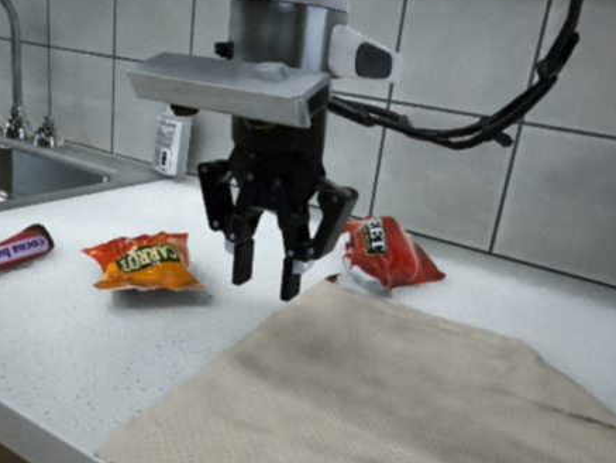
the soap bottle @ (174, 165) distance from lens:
100.0 cm
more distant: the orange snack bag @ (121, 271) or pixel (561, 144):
pixel (561, 144)
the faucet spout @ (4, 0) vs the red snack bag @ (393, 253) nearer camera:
the red snack bag
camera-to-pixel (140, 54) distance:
105.7 cm
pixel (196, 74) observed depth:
32.6 cm
